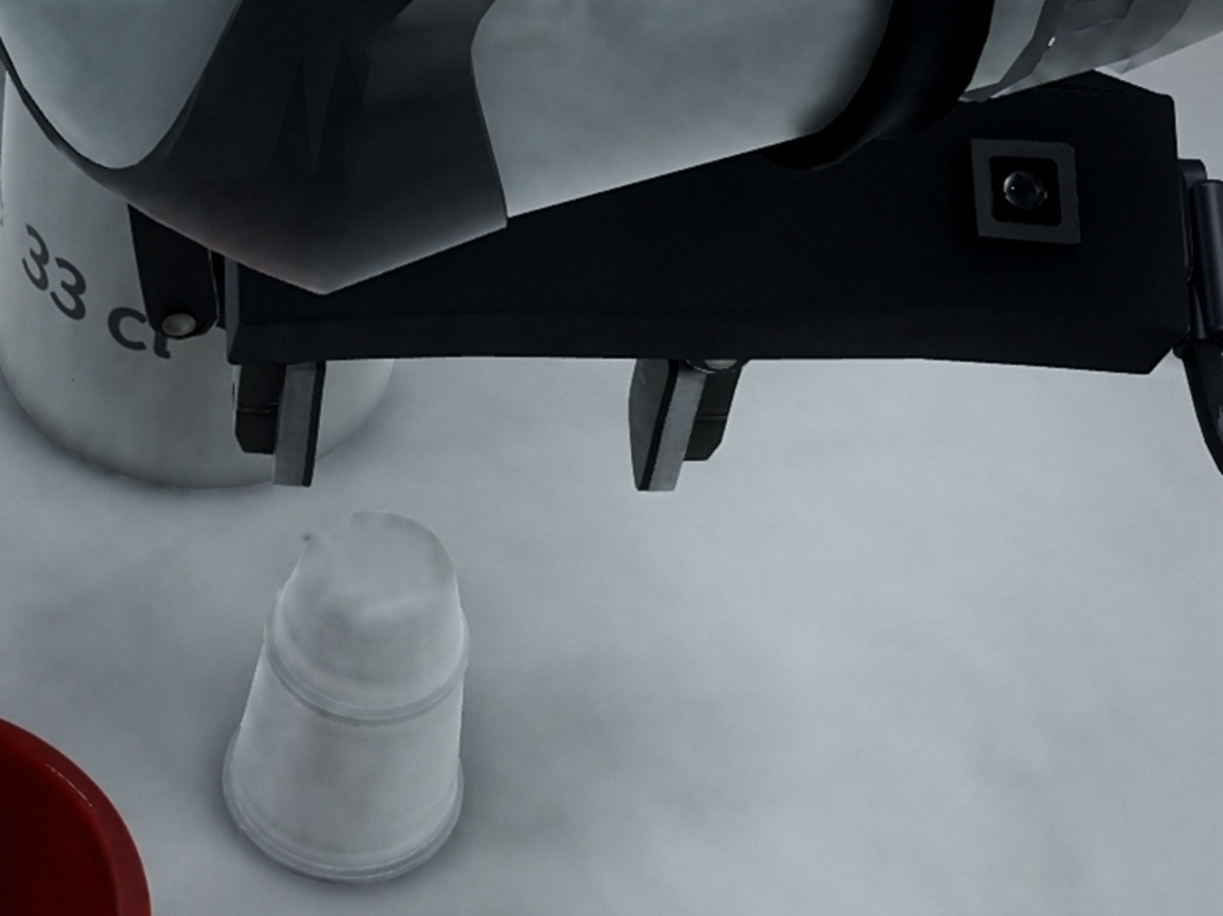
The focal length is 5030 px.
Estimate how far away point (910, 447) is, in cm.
101.9
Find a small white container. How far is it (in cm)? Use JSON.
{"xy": [332, 709], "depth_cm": 90.6}
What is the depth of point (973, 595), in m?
0.998
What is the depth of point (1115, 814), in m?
0.970
